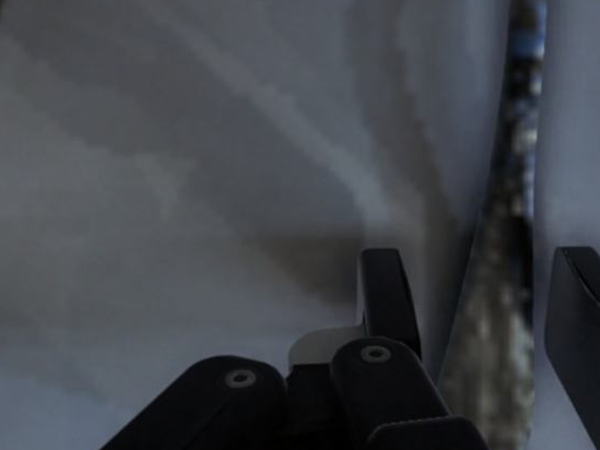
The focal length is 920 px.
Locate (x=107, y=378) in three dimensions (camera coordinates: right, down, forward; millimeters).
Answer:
(-38, 31, 182)

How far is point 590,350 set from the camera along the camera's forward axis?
0.146m

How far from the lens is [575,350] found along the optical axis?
154 mm

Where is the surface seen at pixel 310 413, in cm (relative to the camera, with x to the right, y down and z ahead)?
(0.1, 2.5, 12.1)

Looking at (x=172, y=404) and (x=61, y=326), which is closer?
(x=172, y=404)

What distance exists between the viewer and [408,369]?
119 millimetres

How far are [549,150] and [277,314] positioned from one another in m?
0.059

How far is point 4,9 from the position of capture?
15.4 centimetres

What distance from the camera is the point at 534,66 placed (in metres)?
0.148

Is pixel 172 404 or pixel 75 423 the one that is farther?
pixel 75 423

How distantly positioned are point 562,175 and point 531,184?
12mm

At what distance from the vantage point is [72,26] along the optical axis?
156 millimetres

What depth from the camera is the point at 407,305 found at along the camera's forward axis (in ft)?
0.469

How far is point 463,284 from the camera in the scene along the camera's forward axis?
169 millimetres

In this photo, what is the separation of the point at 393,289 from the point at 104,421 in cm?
7.3

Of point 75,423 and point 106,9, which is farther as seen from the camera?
point 75,423

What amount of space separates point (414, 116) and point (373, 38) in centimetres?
1.6
